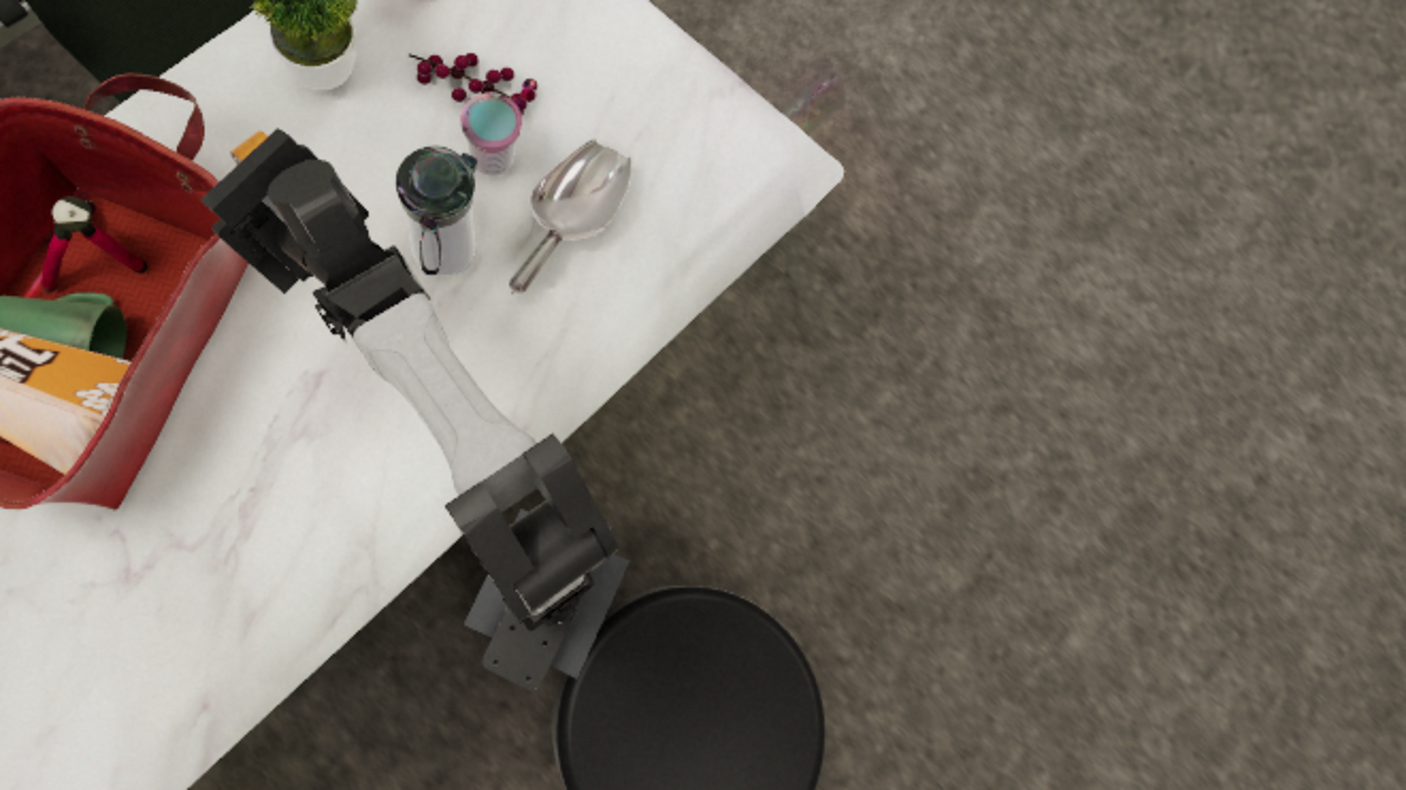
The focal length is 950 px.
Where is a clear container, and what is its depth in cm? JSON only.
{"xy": [420, 177], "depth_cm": 96.2}
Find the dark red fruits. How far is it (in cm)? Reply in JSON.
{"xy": [486, 88], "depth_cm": 120.9}
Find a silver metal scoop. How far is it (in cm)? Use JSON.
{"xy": [591, 192], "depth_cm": 120.5}
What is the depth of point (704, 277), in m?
1.210
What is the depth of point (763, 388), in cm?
193.3
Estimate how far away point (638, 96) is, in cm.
125.9
